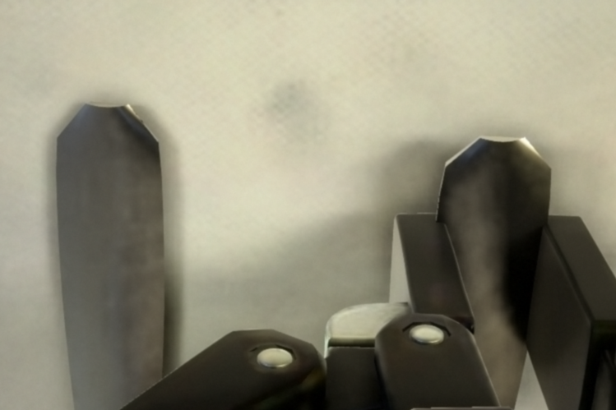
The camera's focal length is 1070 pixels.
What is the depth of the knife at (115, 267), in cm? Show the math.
Actual size ≈ 1.7 cm
Edges: (60, 270), (164, 266)
Size in the image = √((164 − 60)² + (270 − 266)²) = 104 px
Depth = focal length × actual size ÷ size in the image = 1070 × 1.7 ÷ 104 = 17.5 cm
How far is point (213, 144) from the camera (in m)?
0.17
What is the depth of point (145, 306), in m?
0.18
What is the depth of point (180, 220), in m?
0.18
